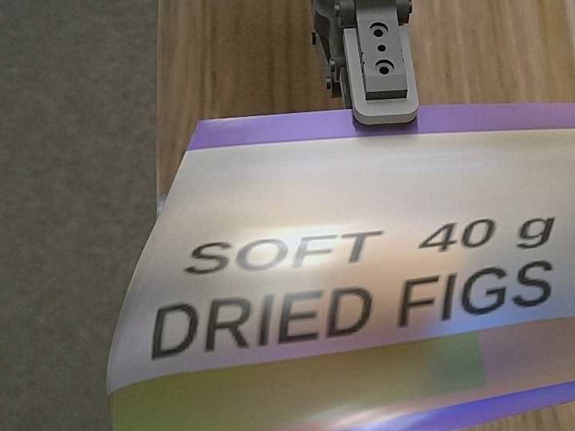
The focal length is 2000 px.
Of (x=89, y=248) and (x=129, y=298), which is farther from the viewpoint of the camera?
(x=89, y=248)

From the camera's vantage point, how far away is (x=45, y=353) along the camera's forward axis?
194.3cm

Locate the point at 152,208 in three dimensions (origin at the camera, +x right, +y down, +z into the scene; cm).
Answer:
(-13.8, -0.7, 206.4)

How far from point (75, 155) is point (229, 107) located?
43.93 inches

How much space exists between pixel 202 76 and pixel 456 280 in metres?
0.409

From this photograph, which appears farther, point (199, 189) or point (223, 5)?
point (223, 5)

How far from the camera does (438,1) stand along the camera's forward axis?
1058 millimetres

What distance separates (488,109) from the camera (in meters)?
0.694

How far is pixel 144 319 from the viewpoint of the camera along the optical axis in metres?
0.624

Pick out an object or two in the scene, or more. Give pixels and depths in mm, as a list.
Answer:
- snack packet (353, 242): 624 mm

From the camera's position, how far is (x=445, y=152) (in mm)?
676

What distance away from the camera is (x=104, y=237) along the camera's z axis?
6.678ft

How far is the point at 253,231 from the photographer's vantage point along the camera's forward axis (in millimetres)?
627

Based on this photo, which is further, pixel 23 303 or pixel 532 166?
pixel 23 303

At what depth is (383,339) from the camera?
2.031 feet

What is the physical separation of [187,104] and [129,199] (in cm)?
107.6

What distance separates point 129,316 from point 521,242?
12.5 cm

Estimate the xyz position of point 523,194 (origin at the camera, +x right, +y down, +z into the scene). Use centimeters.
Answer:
(7.5, -0.7, 64.0)
